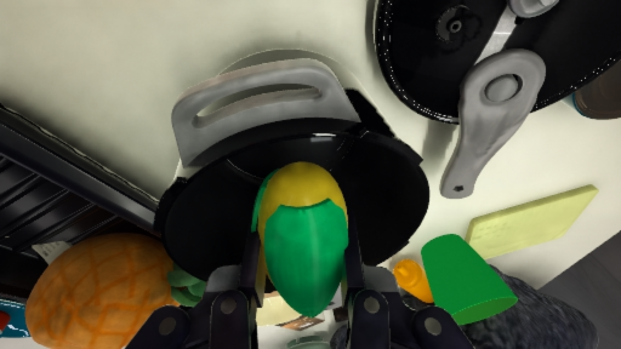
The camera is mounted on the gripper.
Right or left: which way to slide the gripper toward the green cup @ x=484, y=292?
Right.

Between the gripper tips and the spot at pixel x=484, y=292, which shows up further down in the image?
The spot at pixel x=484, y=292.

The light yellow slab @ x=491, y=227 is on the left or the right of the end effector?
Right.

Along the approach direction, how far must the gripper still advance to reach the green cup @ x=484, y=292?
28 mm.

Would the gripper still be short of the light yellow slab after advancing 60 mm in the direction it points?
Yes.

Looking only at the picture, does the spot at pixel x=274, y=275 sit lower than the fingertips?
Yes.

